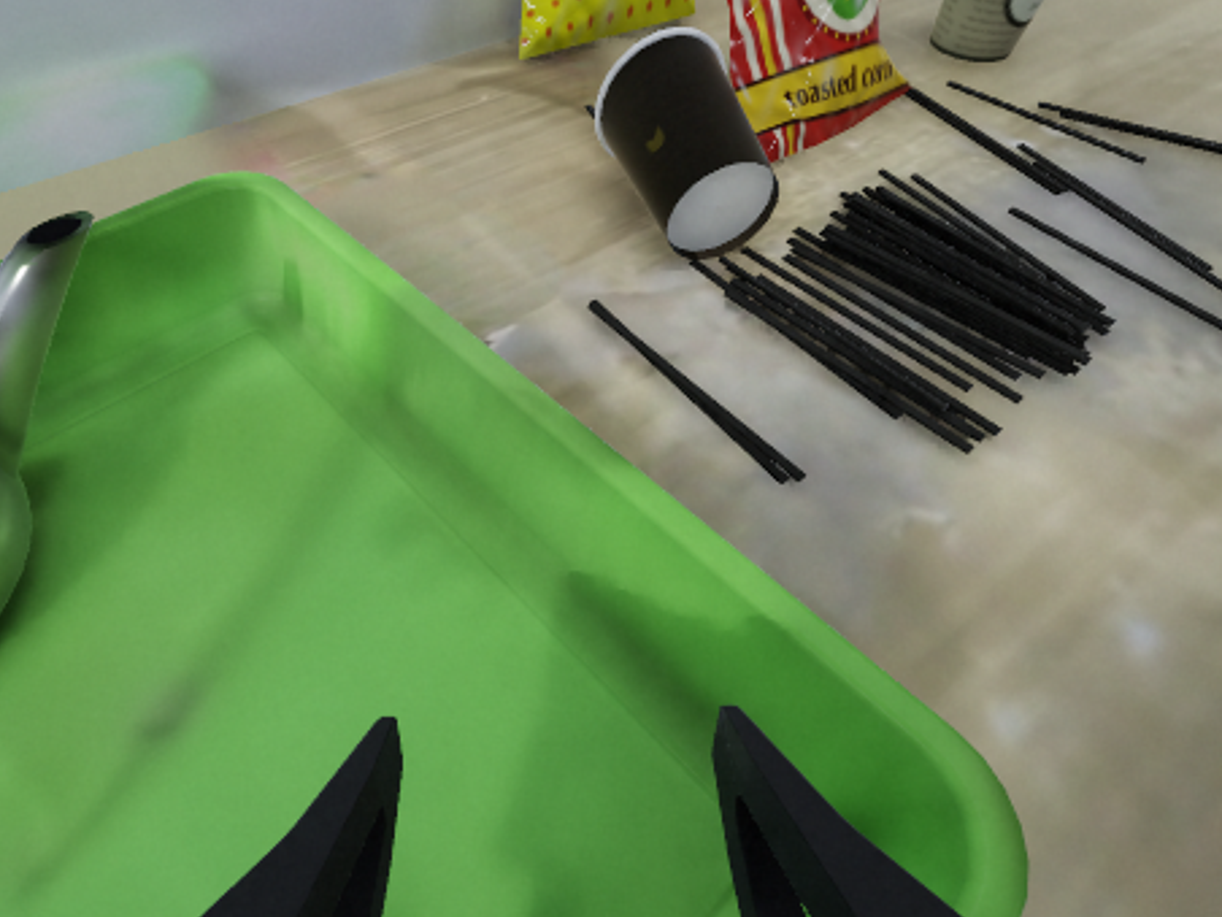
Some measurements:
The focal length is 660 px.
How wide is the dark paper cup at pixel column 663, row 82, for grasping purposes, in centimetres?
5.9 centimetres
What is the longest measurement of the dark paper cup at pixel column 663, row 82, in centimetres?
10.7 centimetres
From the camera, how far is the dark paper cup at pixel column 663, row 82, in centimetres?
30.5 centimetres
